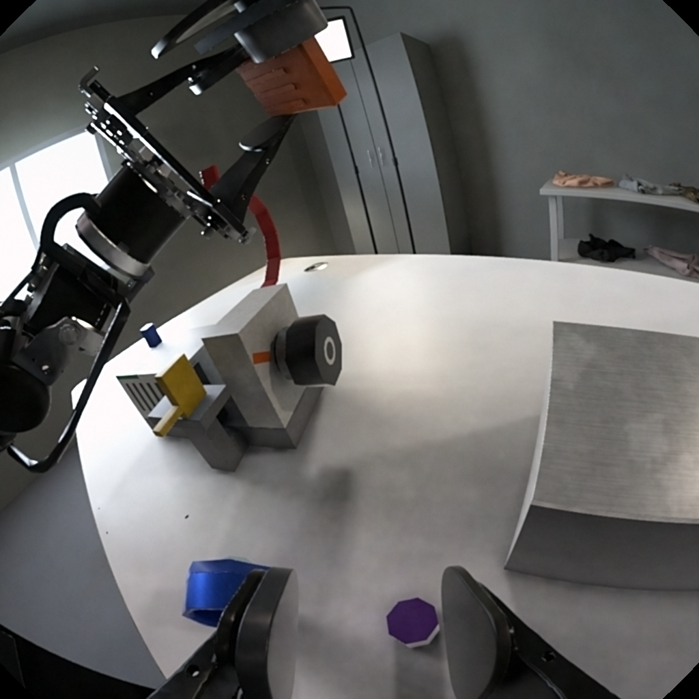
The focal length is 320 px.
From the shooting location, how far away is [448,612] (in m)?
0.074

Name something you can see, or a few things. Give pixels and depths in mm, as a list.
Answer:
- grey toy machine (193, 394): 225 mm

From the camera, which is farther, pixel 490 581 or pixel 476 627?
pixel 490 581

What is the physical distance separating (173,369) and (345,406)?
184 mm

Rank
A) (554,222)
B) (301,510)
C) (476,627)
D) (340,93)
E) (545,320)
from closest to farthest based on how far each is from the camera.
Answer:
(476,627), (340,93), (301,510), (545,320), (554,222)

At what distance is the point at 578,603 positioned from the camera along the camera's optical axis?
0.382 feet

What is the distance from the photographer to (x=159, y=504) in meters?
0.268

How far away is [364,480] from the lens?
251 mm

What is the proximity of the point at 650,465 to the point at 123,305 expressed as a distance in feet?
0.889

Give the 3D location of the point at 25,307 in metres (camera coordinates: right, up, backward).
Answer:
(-0.237, 0.031, -0.150)

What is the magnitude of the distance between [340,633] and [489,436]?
194 millimetres

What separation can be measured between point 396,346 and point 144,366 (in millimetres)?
310

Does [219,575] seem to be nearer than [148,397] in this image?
Yes

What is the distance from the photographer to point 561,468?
115 mm

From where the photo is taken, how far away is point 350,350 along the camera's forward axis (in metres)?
0.431

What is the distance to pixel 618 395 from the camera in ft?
0.436

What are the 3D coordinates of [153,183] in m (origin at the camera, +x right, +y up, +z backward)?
(-0.105, 0.089, -0.136)

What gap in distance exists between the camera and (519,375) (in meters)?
0.305
